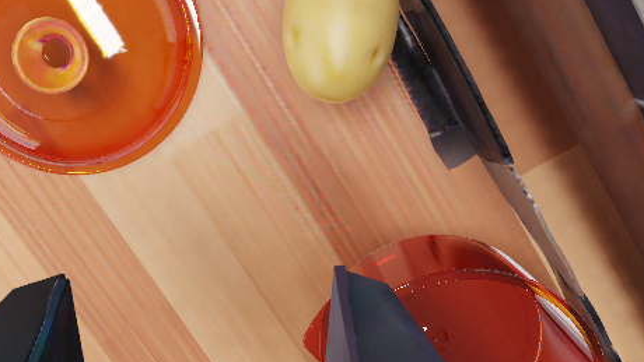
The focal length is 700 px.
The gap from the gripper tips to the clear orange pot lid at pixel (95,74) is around 105 mm.
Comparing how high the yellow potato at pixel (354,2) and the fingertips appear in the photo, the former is higher.
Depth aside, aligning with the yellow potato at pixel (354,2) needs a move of 38 mm right and 32 mm up.
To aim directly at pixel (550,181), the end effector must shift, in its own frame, down.
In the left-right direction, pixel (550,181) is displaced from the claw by 112 mm right.
